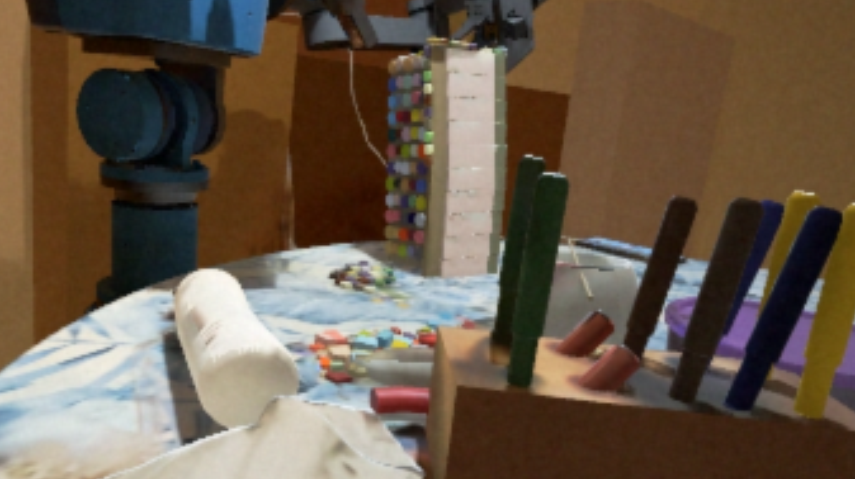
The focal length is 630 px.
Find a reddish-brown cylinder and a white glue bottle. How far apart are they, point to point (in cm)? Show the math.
Reddish-brown cylinder: at (589, 325), depth ~ 34.8 cm
White glue bottle: at (239, 386), depth ~ 35.3 cm
Gap across the image ~ 19.7 cm
Depth gap = 35.3 - 34.8 = 0.5 cm
Straight-line distance = sqrt(gap across the image**2 + depth gap**2) = sqrt(19.7**2 + 0.5**2) = 19.7 cm
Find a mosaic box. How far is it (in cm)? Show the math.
Location: (460, 145)
Edges: (443, 278), (449, 41)
Apparent size = sqrt((449 - 443)**2 + (278 - 41)**2) = 237 px
Actual size ~ 27.1 cm
Distance from the camera = focal length * actual size / apparent size = 630 * 27.1 / 237 = 72.0 cm
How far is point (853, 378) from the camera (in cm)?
34.7
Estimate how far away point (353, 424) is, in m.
0.363
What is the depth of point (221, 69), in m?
0.766
